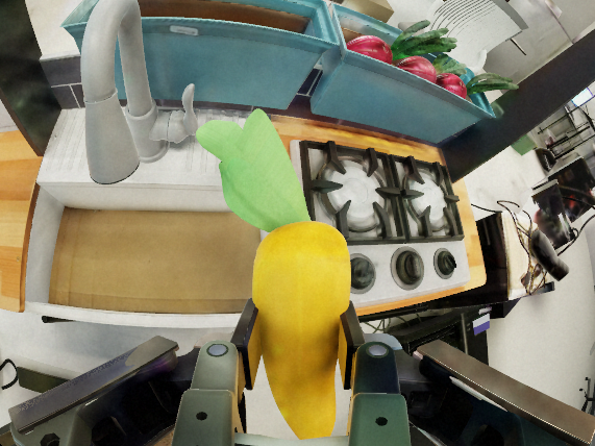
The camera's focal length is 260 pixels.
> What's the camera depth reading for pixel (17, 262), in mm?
184
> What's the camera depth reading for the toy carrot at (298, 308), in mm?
93
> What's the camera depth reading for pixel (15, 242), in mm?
188
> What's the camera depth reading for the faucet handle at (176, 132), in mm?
244
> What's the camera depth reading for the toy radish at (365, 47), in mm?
227
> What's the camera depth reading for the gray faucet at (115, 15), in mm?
83
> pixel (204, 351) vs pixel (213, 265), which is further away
pixel (213, 265)
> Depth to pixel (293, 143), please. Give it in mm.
340
